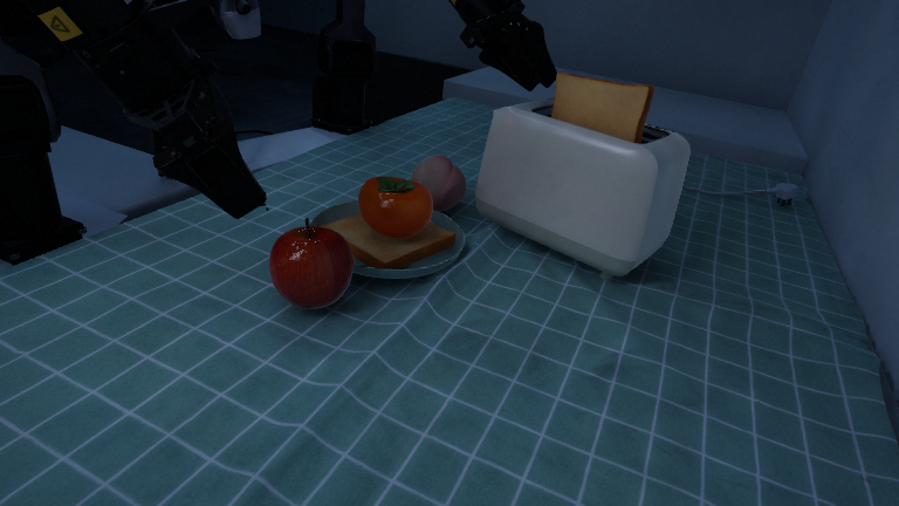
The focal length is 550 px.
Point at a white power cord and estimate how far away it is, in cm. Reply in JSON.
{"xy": [779, 192], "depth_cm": 94.3}
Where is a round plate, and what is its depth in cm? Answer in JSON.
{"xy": [425, 269], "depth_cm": 58.0}
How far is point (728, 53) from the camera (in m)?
1.636
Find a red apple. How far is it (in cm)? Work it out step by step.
Location: (314, 284)
Endpoints: (272, 247), (348, 285)
Size in pixels = √((348 − 272)² + (285 − 247)²) = 85 px
True size ≈ 7.7 cm
Depth = focal length × true size / size in pixels = 550 × 7.7 / 85 = 49.8 cm
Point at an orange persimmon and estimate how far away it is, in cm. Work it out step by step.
Location: (382, 193)
Endpoints: (358, 198), (430, 216)
Size in pixels = √((430 − 358)² + (216 − 198)²) = 74 px
True size ≈ 8.2 cm
Depth = focal length × true size / size in pixels = 550 × 8.2 / 74 = 60.9 cm
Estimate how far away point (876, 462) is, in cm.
43.3
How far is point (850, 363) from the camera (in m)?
0.537
